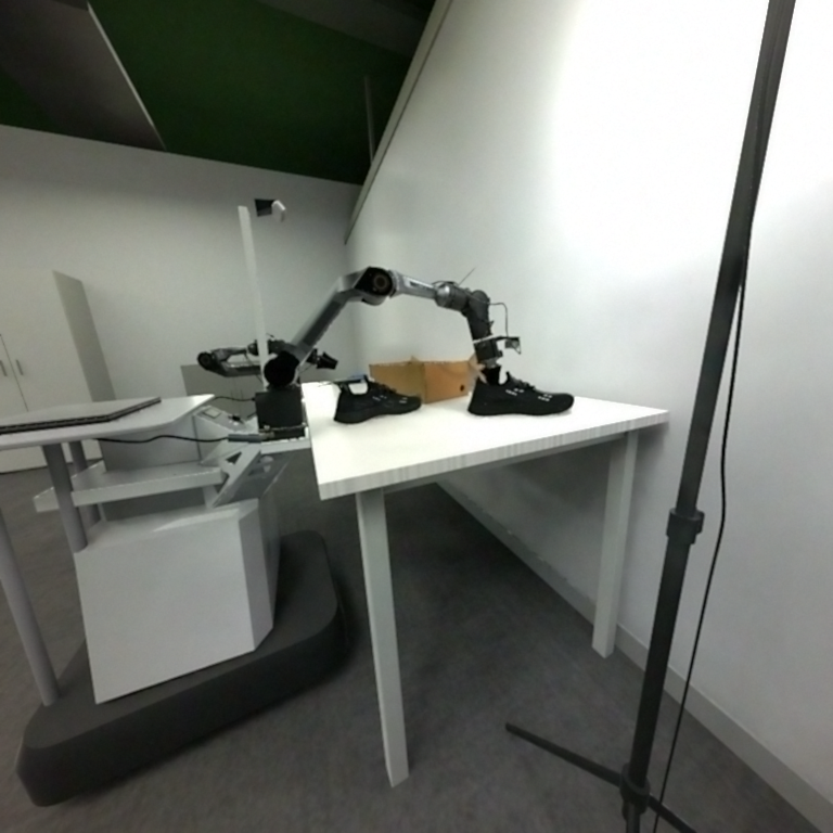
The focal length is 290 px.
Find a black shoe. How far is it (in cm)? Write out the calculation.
Pixel: (382, 396)
Opposite edges: (371, 377), (378, 416)
Size in pixels = sqrt((378 - 371)^2 + (416 - 377)^2) = 40 px
Real size ≈ 10.7 cm
Depth = focal length * real size / size in pixels = 290 * 10.7 / 40 = 77.6 cm
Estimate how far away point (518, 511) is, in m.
1.300
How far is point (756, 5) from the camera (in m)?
0.507
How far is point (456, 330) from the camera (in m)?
1.592
